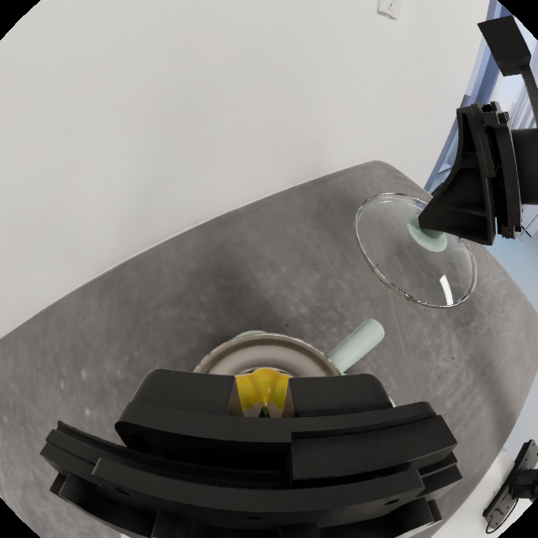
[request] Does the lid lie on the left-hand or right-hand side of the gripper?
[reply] Right.
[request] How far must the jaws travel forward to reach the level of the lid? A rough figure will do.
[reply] 9 cm.
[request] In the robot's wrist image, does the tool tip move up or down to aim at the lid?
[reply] Up.
